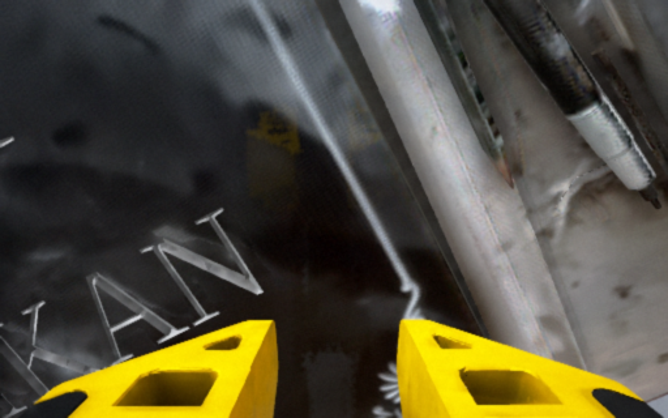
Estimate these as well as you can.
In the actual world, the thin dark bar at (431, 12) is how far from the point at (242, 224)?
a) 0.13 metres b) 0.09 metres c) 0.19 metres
b
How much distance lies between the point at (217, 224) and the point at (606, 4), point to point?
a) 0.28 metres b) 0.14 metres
b
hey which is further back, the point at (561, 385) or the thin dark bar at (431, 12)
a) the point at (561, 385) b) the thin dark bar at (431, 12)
b
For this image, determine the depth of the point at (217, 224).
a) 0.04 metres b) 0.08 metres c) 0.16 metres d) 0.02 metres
c
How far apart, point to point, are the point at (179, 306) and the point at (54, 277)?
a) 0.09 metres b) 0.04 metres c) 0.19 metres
b
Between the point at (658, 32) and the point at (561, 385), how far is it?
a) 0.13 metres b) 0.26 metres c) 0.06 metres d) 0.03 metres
a
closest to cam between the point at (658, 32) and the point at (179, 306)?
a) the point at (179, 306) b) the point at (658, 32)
b
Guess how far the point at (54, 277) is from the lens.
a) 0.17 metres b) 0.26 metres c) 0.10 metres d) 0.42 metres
a
